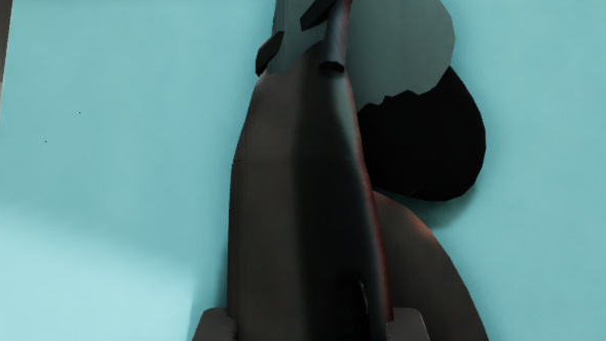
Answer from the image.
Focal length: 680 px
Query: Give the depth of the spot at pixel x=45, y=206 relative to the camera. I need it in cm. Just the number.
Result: 16.6
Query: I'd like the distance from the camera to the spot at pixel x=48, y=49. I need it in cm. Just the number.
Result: 17.8
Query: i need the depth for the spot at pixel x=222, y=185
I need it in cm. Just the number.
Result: 16.7
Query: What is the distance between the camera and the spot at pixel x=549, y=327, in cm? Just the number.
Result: 15.6
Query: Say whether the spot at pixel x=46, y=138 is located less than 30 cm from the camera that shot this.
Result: yes
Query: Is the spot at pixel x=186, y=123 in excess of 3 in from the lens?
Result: yes
